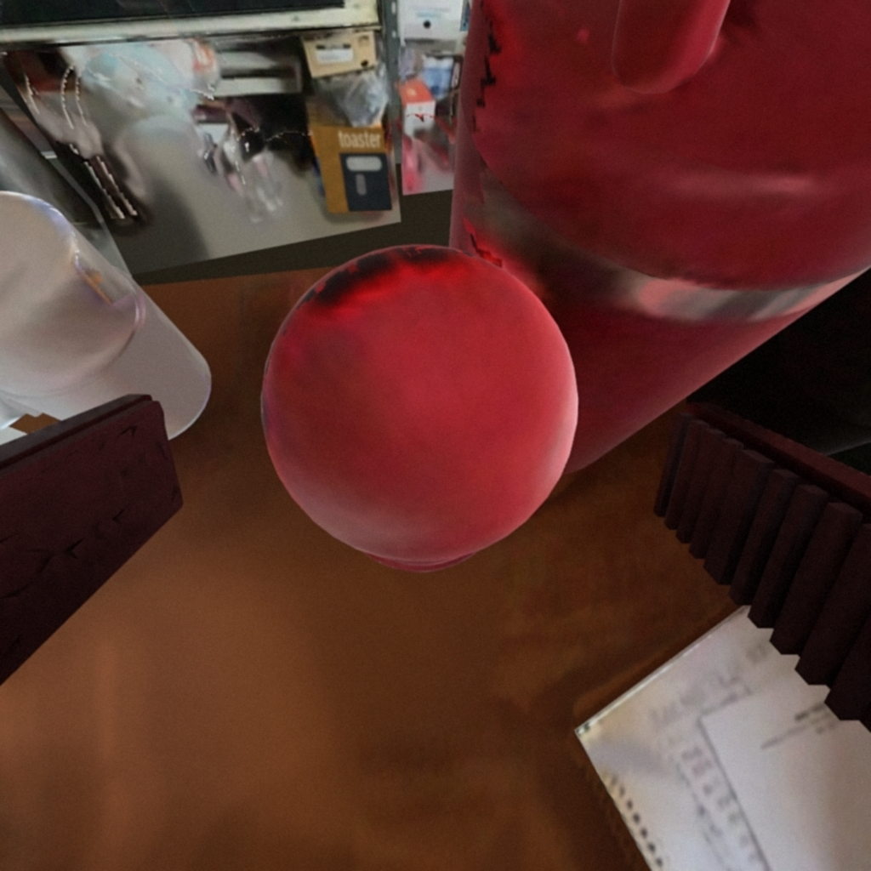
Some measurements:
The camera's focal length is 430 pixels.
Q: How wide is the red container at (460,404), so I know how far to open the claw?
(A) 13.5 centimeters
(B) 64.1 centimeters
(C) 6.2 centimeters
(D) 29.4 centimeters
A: C
